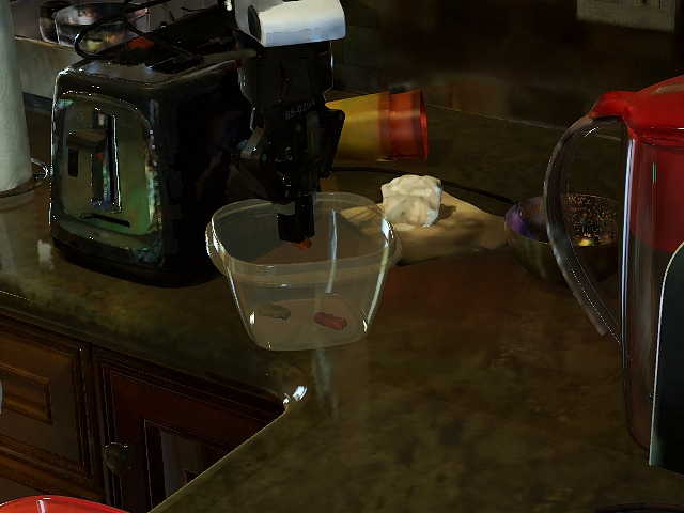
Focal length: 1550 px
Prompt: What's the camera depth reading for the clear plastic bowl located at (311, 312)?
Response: 1.25 m

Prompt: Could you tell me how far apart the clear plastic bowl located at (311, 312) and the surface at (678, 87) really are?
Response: 0.36 m

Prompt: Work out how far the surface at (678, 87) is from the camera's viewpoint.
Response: 1.06 m

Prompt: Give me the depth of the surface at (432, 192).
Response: 1.52 m

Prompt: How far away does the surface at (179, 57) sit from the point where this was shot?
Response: 1.22 m

